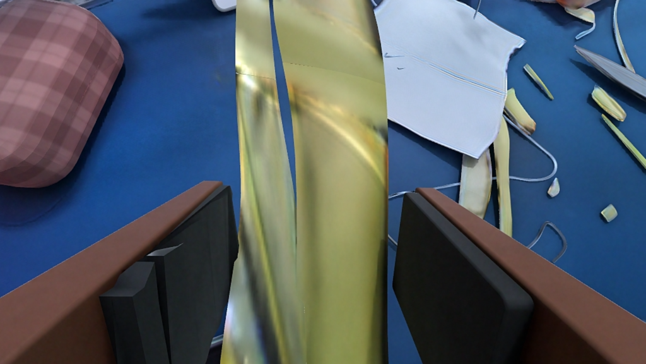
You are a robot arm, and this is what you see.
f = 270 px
Would you say the leaf stub seen at <599, 98> is less than 8.4 inches from the gripper's fingertips? Answer: No.
From the wrist camera's point of view, how high or low is the thick leaf stub seen at <510, 101> relative to the gripper's aim? Answer: Up by 1.2 inches.
does the tool need to go right to center on the thick leaf stub seen at <510, 101> Answer: Yes.
How far forward along the gripper's axis does the thick leaf stub seen at <510, 101> sit relative to the gripper's fingertips? Answer: Approx. 8.0 inches.
